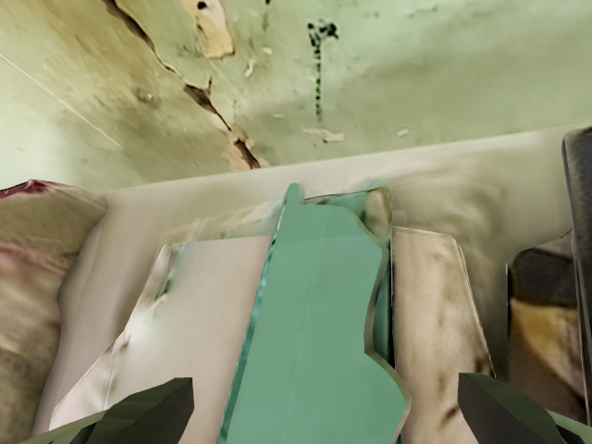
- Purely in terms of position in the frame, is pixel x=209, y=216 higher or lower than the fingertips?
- Pixel x=209, y=216 is higher in the frame.
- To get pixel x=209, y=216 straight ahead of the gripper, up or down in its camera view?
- It's up.
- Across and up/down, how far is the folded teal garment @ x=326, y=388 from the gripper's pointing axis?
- You'd move 2 millimetres left and 34 millimetres down.
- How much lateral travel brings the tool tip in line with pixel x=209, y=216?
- 103 millimetres left, roughly.
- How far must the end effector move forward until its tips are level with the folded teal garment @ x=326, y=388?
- Around 59 millimetres forward.
